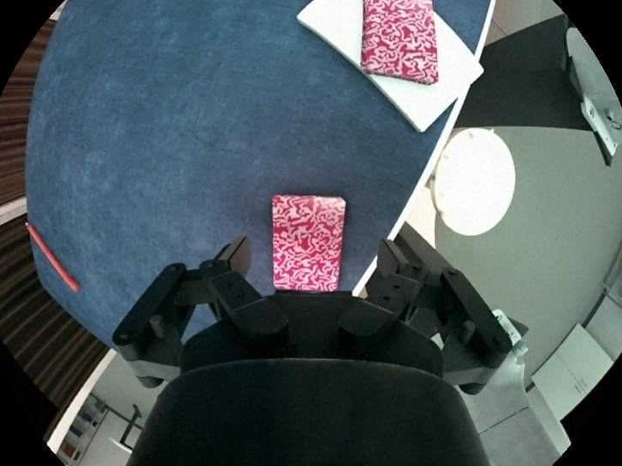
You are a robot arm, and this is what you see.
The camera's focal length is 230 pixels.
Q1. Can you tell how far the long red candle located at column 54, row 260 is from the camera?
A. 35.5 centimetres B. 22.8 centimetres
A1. B.

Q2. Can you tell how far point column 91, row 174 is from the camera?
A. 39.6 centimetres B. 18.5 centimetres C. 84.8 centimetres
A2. B.

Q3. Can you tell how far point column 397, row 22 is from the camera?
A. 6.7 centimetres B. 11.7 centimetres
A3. B.

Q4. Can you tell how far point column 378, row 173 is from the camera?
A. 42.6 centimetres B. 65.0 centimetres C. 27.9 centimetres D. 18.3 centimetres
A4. D.

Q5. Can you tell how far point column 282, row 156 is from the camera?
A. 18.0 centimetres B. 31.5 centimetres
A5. A.

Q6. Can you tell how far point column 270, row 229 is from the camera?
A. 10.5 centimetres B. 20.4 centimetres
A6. B.

